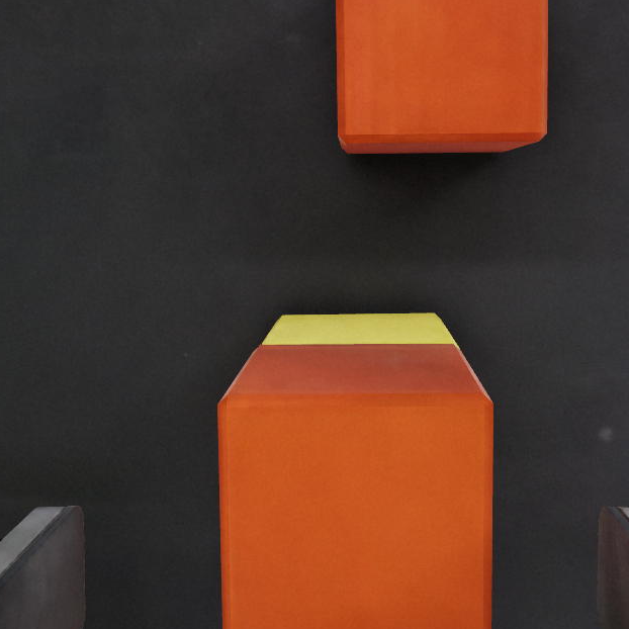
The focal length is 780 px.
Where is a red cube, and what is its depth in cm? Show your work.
Location: (349, 455)
Opposite edges: (219, 500), (492, 500)
Size in pixels = 492 - 219 = 273 px
Actual size ≈ 4.9 cm
Distance from the camera = focal length * actual size / size in pixels = 780 * 4.9 / 273 = 14.0 cm
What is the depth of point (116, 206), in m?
0.237
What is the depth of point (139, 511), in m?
0.245
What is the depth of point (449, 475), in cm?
14.1
